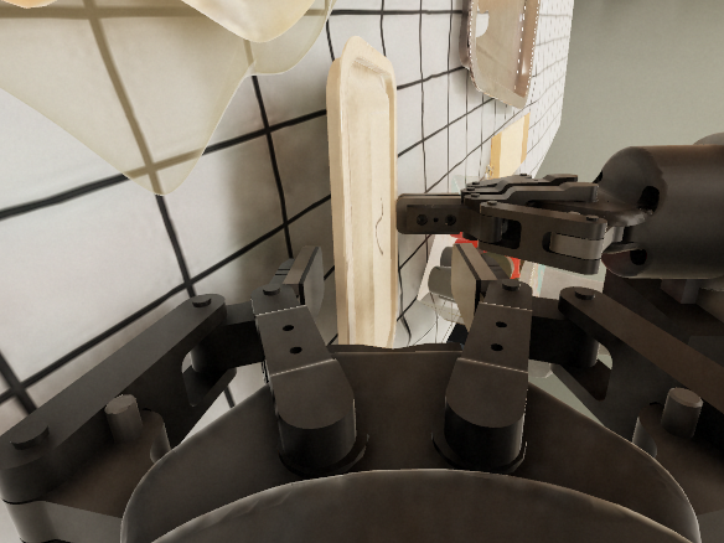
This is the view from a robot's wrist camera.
- measured depth of point (284, 299): 4.4 in
- camera depth of the beige box lid @ (370, 309): 6.8 in
- far object point (6, 217) vs the tray @ (484, 56): The tray @ (484, 56)
- measured depth of point (189, 372): 4.6 in
- farthest of point (709, 198) and point (153, 351): Point (709, 198)
- Distance (the beige box lid @ (370, 309), the tray @ (484, 56)): 11.1 in
- straight-line distance point (709, 198) to point (284, 299): 8.1 in
